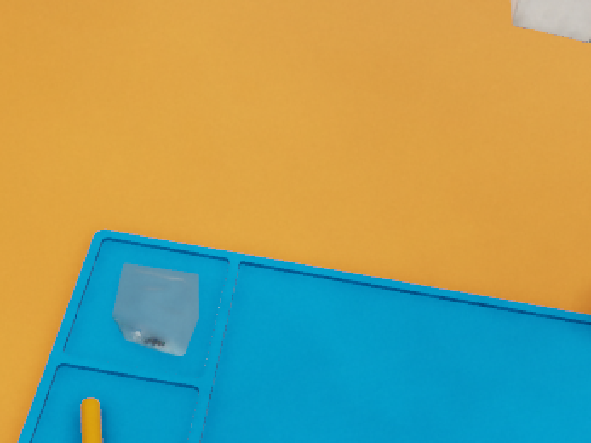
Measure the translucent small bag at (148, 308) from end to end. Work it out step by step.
True size ≈ 3.9 cm
Edge pixels: (114, 303), (199, 317)
Size in pixels = √((199 - 114)² + (317 - 303)²) = 86 px
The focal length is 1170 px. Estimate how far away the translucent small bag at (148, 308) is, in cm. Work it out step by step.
Depth = focal length × true size / size in pixels = 1170 × 3.9 / 86 = 53.1 cm
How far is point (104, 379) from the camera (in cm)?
50.4
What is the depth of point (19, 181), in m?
0.594
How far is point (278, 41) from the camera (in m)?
0.719
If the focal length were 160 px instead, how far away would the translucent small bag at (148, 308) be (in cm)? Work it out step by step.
Depth = focal length × true size / size in pixels = 160 × 3.9 / 86 = 7.3 cm
